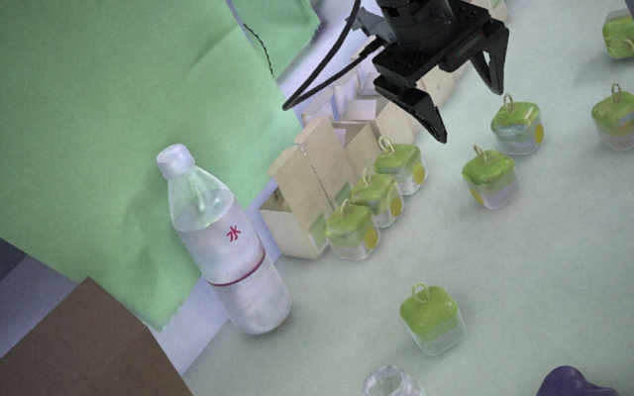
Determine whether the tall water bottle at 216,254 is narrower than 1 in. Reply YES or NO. NO.
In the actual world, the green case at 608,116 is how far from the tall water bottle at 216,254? 16.0 in.
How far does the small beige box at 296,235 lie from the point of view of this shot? 43.4 in.
